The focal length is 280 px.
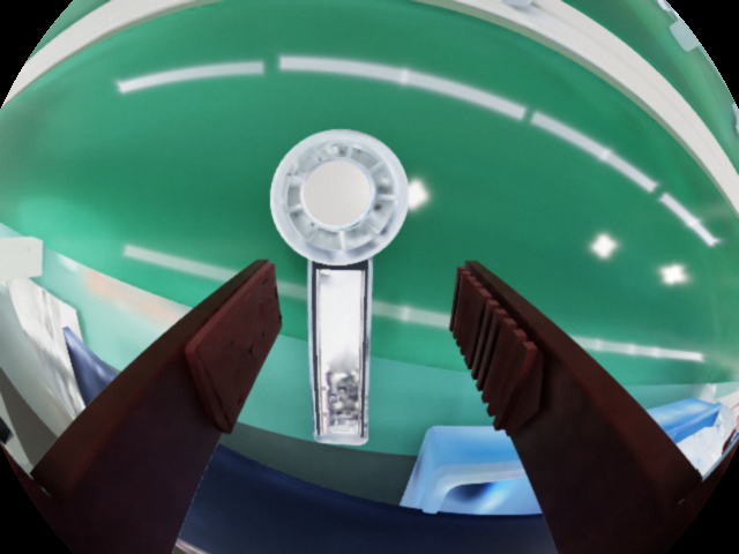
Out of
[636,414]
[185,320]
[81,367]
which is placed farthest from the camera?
[81,367]

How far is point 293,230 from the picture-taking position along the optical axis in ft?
0.346

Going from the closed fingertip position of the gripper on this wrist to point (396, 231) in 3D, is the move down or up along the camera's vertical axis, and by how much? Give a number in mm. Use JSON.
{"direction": "up", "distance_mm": 23}

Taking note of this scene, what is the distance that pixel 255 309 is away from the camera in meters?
0.061

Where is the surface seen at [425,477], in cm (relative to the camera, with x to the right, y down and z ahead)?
(3.3, 11.9, 13.5)

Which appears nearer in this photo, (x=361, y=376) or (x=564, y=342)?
(x=564, y=342)

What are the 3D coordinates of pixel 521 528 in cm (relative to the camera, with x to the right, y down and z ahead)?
(9.9, 16.4, 11.0)

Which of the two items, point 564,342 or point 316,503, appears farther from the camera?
point 316,503

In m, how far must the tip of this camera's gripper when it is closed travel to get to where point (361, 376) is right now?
0.065

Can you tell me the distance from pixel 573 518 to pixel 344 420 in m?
0.129

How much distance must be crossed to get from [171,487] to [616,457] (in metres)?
0.058

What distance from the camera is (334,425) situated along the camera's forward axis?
13.4 cm

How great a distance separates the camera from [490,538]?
11.1 centimetres

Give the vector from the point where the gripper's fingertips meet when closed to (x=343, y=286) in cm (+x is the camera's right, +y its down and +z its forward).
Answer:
(-1.1, -0.1, 4.8)

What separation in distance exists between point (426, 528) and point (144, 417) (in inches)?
6.20

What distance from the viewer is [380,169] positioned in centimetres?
10.8

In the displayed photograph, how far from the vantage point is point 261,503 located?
4.15 inches

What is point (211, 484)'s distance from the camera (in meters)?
0.105

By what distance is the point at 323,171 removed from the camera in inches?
3.95

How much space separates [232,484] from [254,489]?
0.012m

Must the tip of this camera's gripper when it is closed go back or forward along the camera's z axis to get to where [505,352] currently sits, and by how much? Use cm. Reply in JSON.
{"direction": "back", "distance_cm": 3.3}

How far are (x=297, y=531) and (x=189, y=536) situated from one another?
11.1 cm

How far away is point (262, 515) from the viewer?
10.7cm

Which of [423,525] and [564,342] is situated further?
[423,525]

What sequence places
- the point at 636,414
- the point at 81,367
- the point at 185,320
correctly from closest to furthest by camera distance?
the point at 636,414, the point at 185,320, the point at 81,367

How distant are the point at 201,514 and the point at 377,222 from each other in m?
0.206

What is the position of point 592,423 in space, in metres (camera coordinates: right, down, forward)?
(0.028, 0.018, 0.023)
